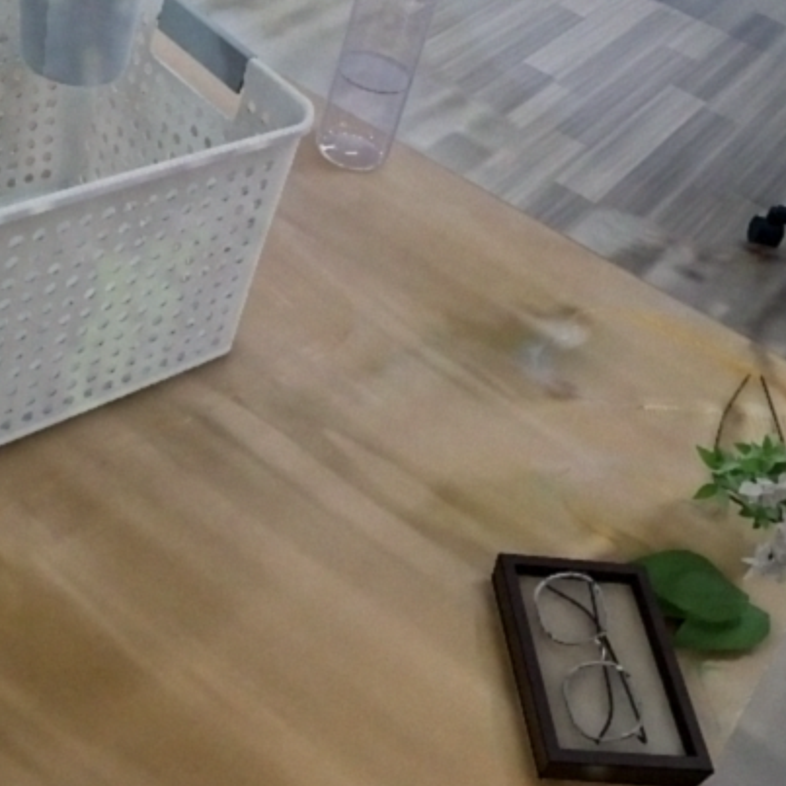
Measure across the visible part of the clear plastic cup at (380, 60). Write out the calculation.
True size ≈ 6.7 cm
Opposite edges: (339, 48), (415, 70)
Apparent size = √((415 - 339)² + (70 - 48)²) = 79 px
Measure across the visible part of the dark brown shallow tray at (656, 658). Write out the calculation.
True size ≈ 14.7 cm
Opposite edges: (576, 559), (627, 783)
Apparent size = √((627 - 576)² + (783 - 559)²) = 230 px
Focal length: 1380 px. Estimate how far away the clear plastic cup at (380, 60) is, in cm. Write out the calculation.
Depth = focal length · true size / apparent size = 1380 · 6.7 / 79 = 117.0 cm
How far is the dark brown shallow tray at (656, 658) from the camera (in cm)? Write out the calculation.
Depth = focal length · true size / apparent size = 1380 · 14.7 / 230 = 88.2 cm
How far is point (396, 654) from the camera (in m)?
0.835
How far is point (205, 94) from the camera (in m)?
1.287
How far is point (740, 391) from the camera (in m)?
1.104
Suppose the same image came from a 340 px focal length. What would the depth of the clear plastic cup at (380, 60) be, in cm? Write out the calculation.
Depth = focal length · true size / apparent size = 340 · 6.7 / 79 = 28.8 cm
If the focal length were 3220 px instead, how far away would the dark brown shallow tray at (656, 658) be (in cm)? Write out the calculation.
Depth = focal length · true size / apparent size = 3220 · 14.7 / 230 = 205.8 cm
